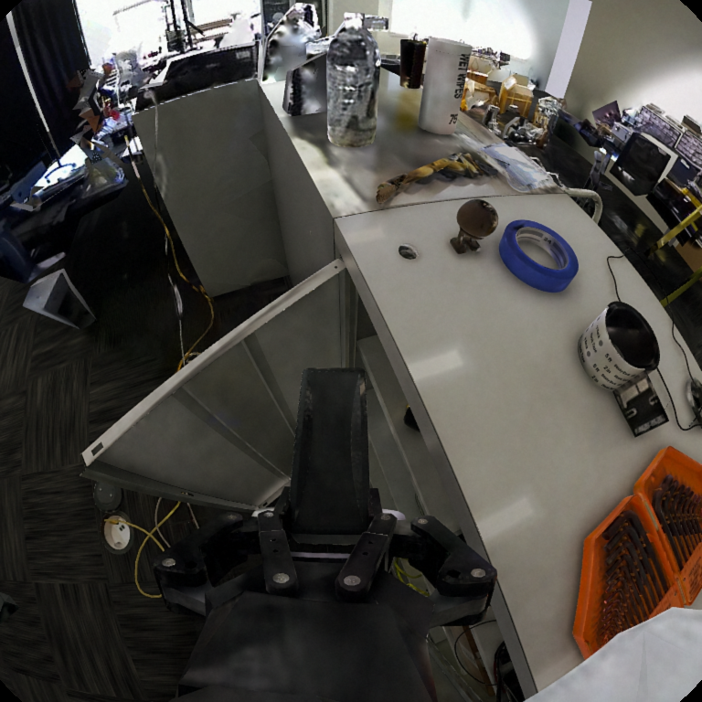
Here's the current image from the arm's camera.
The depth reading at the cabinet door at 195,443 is 48.2 centimetres.
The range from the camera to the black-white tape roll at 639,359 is 28.4 centimetres.
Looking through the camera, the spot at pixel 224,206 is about 125.3 centimetres away.
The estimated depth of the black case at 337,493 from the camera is 17.9 centimetres.
